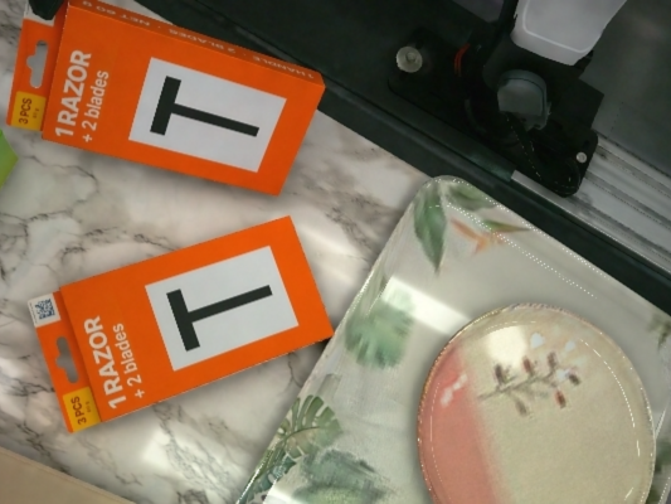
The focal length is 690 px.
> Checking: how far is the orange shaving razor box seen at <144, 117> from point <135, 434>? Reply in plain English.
The distance of the orange shaving razor box seen at <144, 117> from point <135, 434> is about 228 millimeters.
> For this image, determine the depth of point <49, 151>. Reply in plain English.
The estimated depth of point <49, 151> from the camera is 537 millimeters.
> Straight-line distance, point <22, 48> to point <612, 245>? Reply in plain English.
Taking depth into account, point <22, 48> and point <612, 245> are 517 millimeters apart.
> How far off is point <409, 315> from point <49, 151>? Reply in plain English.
The Euclidean distance from point <49, 151> to point <409, 315> measures 310 millimeters.
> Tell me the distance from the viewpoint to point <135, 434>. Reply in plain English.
Point <135, 434> is at a depth of 507 millimeters.
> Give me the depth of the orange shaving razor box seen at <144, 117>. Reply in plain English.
The camera is separated from the orange shaving razor box seen at <144, 117> by 492 millimeters.
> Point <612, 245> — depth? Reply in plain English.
Point <612, 245> lies at roughly 646 millimeters from the camera.
